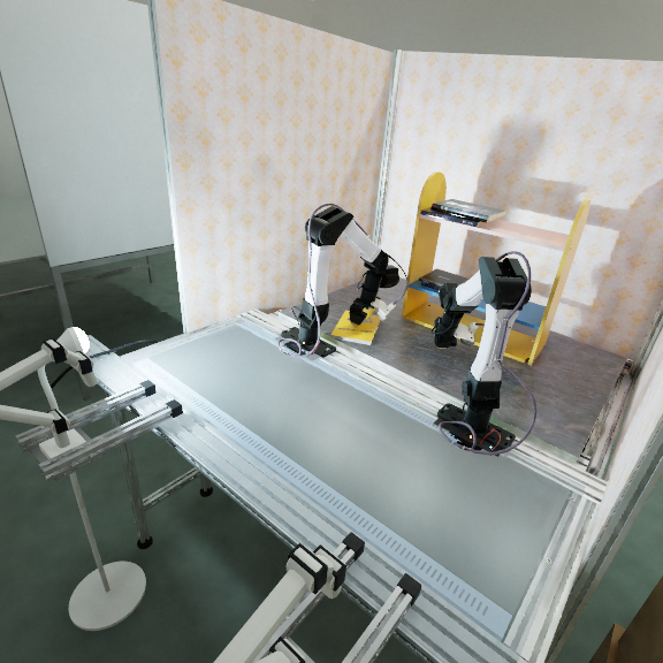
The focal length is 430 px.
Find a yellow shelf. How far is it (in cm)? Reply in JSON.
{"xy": [540, 318], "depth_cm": 146.4}
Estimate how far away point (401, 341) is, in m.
1.52
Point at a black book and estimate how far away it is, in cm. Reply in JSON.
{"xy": [444, 204], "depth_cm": 148.5}
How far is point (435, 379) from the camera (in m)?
1.33
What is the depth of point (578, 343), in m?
1.65
